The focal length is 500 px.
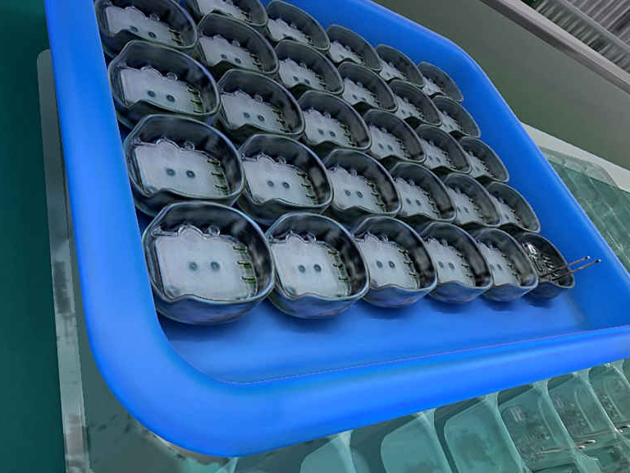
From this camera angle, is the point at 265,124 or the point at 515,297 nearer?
the point at 265,124

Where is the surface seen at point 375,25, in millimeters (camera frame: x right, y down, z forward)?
(27, -95, 229)

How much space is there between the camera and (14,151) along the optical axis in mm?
142

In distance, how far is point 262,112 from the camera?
155mm

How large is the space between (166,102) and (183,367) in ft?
0.272

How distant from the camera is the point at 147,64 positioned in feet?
0.446

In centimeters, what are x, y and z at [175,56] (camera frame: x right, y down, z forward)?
(-3.8, -4.9, 13.7)

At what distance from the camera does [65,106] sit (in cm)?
8.9

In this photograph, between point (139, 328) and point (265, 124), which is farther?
point (265, 124)

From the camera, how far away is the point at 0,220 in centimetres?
12.8

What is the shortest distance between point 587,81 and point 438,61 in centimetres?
63.7

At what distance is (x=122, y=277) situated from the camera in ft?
0.247

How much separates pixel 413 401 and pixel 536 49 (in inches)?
28.81

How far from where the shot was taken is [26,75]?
16.0 centimetres

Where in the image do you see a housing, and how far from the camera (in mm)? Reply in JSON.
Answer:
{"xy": [207, 269], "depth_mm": 108}

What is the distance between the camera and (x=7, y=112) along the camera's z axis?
148 mm

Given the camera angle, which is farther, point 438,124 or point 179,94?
point 438,124
